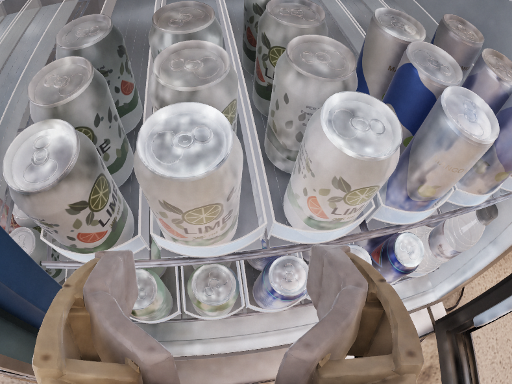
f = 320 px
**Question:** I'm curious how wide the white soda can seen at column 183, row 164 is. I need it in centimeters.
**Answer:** 6.1 cm

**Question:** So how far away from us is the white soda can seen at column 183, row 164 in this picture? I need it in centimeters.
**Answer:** 16.6 cm

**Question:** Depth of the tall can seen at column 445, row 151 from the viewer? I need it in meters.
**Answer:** 0.176 m

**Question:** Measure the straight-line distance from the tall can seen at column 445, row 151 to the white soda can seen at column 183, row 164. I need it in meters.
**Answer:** 0.173 m

